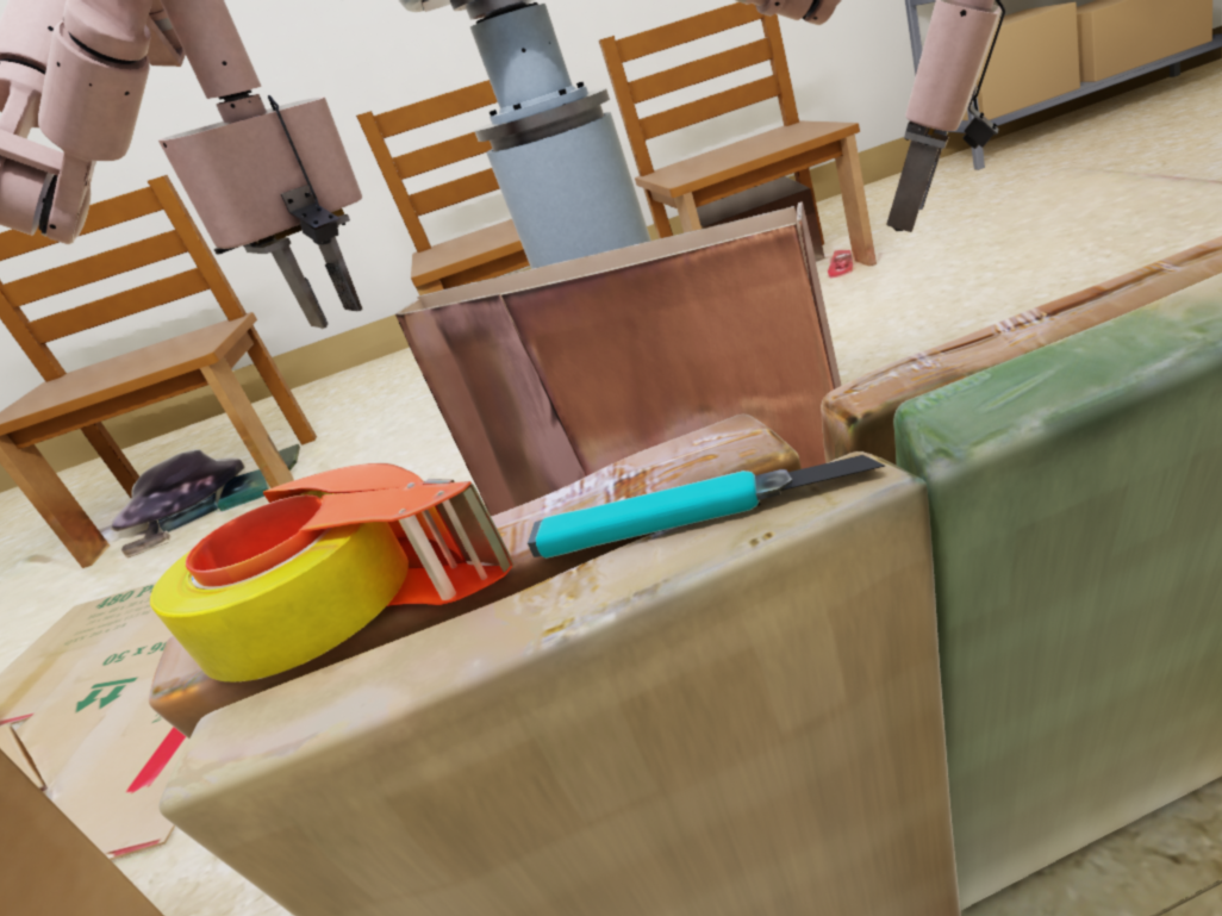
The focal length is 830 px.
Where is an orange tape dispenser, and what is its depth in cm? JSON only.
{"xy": [265, 575], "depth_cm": 44.9}
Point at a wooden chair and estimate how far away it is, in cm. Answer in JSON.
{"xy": [679, 192], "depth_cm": 254.6}
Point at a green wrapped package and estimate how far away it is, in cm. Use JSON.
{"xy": [1179, 499], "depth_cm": 53.5}
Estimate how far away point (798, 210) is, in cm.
83.3
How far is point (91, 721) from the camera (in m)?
1.656
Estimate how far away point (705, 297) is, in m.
0.841
